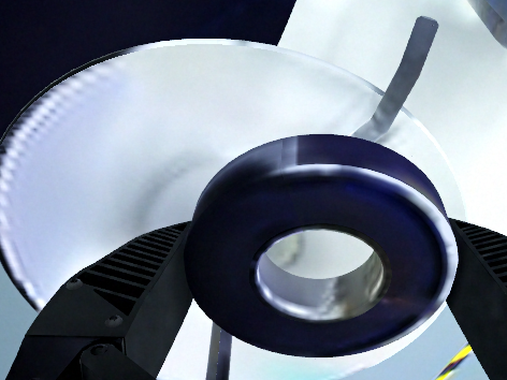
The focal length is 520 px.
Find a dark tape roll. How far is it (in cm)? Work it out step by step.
Position in the image: (307, 181)
Edges: (184, 245), (456, 245)
Apparent size = 456 - 184 = 272 px
Actual size ≈ 8.2 cm
Distance = focal length * actual size / apparent size = 520 * 8.2 / 272 = 15.7 cm
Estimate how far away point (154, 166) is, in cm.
19.0
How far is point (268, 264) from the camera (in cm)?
18.2
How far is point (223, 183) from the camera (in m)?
0.152
